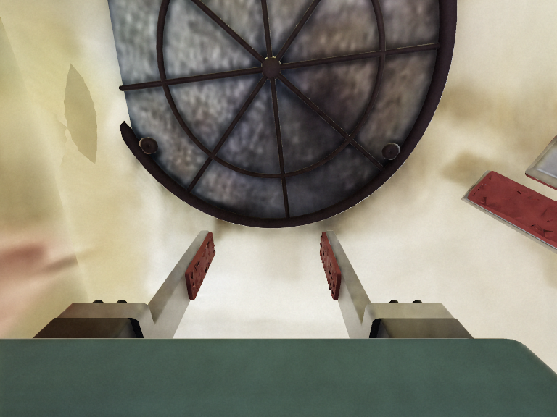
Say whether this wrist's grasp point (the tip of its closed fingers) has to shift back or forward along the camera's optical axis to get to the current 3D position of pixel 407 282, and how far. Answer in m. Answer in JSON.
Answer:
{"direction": "forward", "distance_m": 0.024}

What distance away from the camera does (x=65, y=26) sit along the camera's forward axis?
0.299ft

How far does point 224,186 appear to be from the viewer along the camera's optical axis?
134mm

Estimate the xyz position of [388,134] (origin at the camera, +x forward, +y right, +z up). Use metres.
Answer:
(0.123, 0.060, 0.040)

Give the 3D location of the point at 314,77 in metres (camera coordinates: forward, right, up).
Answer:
(0.114, 0.018, 0.066)

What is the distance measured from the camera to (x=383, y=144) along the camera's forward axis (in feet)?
0.41

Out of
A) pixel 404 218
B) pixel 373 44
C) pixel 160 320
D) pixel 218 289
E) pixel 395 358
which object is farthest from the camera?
pixel 218 289

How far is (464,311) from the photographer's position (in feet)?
0.52

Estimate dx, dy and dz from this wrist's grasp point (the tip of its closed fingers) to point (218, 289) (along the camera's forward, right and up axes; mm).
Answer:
(27, -38, -39)

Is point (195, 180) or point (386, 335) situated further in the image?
point (195, 180)

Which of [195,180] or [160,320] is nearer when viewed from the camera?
[160,320]

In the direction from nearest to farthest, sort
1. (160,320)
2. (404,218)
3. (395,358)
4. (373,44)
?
(395,358) → (160,320) → (373,44) → (404,218)

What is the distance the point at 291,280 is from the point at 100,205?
126mm

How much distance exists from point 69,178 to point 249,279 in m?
0.12

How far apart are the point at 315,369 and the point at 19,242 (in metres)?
0.12

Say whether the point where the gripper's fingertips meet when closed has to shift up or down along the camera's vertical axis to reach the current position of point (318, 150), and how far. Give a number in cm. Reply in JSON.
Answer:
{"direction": "up", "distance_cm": 5.4}

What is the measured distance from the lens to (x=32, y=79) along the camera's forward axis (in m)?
0.08

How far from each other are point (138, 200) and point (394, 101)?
15.1 cm

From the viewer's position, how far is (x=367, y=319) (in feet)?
0.24

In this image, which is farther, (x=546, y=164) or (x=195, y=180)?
(x=195, y=180)

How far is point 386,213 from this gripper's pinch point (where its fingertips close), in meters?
0.08

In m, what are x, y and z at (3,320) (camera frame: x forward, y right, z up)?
(0.086, -0.105, -0.043)

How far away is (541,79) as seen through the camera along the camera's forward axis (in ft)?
0.40

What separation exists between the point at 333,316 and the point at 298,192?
10.9 cm

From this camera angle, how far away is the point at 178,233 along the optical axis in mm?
155

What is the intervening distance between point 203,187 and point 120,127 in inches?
2.00

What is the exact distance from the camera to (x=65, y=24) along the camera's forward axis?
0.09 m
